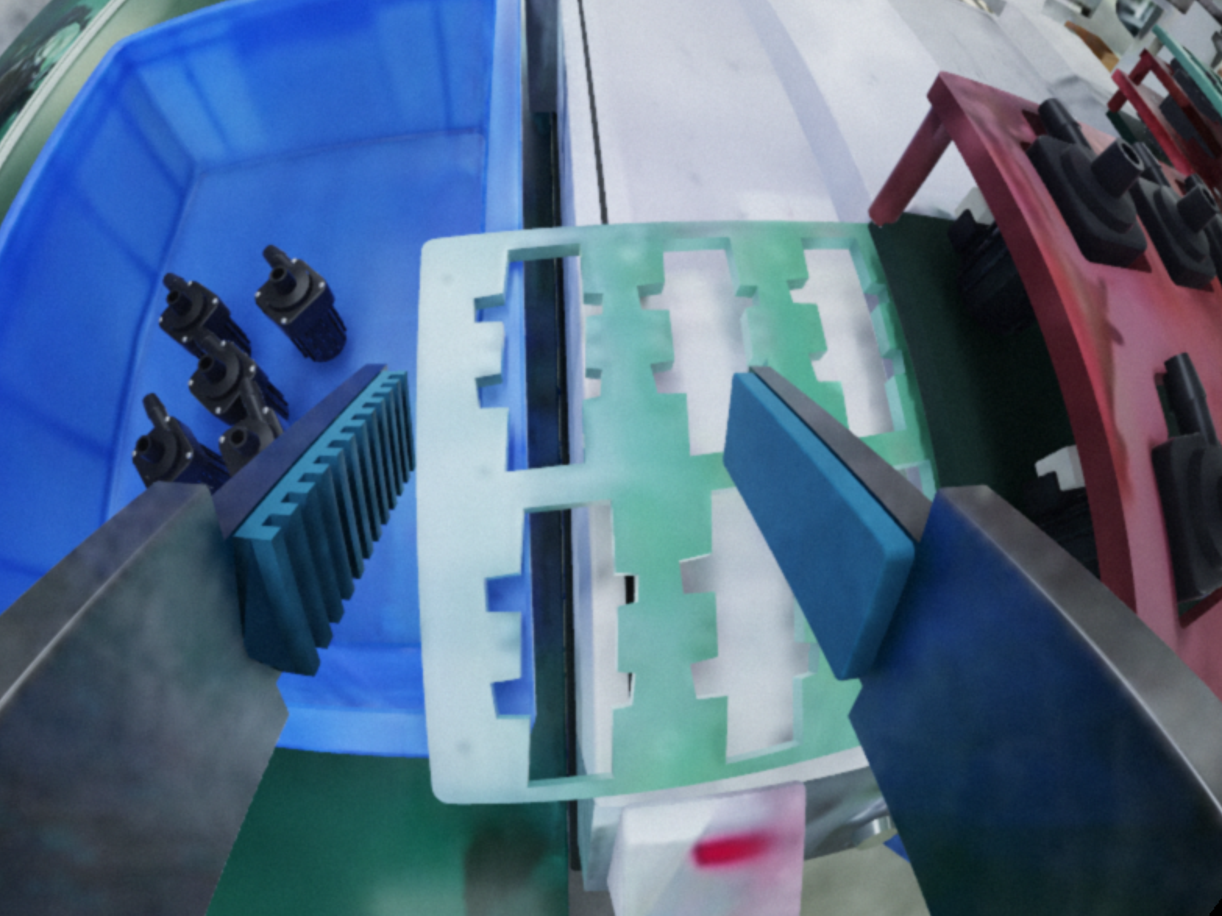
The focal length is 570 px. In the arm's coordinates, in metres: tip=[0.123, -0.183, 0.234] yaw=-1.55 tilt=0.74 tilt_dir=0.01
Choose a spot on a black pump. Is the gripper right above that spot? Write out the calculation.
Black pump: at (208, 384)
Where the gripper would land: (554, 576)
Error right in the image ≈ -0.201 m
Error up in the image ≈ 0.085 m
Image right, in the arm's axes = (cos(yaw), sin(yaw)) = (cos(-1.55), sin(-1.55)) = (0.021, -1.000)
Image up, in the arm's axes = (-sin(yaw), cos(yaw)) = (1.000, 0.021)
Move = error right × image right + error up × image up = -0.201 × (0.021, -1.000) + 0.085 × (1.000, 0.021) = (0.081, 0.203) m
New position = tip + move = (0.123, -0.183) + (0.081, 0.203) = (0.204, 0.020) m
Length of the move = √(0.081² + 0.203²) = 0.219 m
Lined up (within 0.02 m)? 0.219 ≥ 0.02, so no
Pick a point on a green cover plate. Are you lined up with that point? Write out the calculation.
Green cover plate: at (660, 657)
Where the gripper would land: (554, 576)
Error right in the image ≈ 0.029 m
Error up in the image ≈ -0.042 m
Image right, in the arm's axes = (cos(yaw), sin(yaw)) = (cos(-1.55), sin(-1.55)) = (0.021, -1.000)
Image up, in the arm's axes = (-sin(yaw), cos(yaw)) = (1.000, 0.021)
Move = error right × image right + error up × image up = 0.029 × (0.021, -1.000) + (-0.042) × (1.000, 0.021) = (-0.041, -0.030) m
New position = tip + move = (0.123, -0.183) + (-0.041, -0.030) = (0.082, -0.213) m
Length of the move = √((-0.041)² + (-0.030)²) = 0.051 m
Lined up (within 0.02 m)? 0.051 ≥ 0.02, so no
